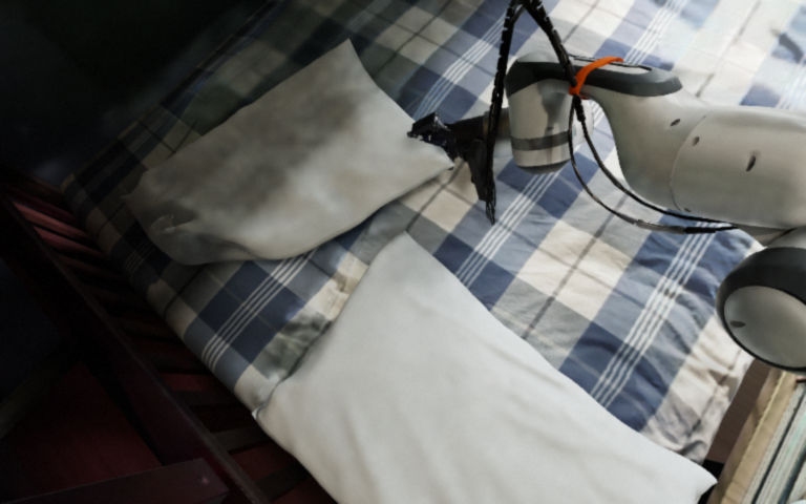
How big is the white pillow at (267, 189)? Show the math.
Actual size: about 56.0 cm
Edge pixels: (167, 255), (397, 104)
Size in the image = sqrt((397 - 167)^2 + (255 - 104)^2) = 275 px
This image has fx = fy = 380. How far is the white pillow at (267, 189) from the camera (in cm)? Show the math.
Depth = focal length * actual size / size in the image = 380 * 56.0 / 275 = 77.4 cm
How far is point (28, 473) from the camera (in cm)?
139.7
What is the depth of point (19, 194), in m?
0.868
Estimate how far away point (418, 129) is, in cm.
72.0
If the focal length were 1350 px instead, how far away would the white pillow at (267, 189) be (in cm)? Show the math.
Depth = focal length * actual size / size in the image = 1350 * 56.0 / 275 = 274.9 cm
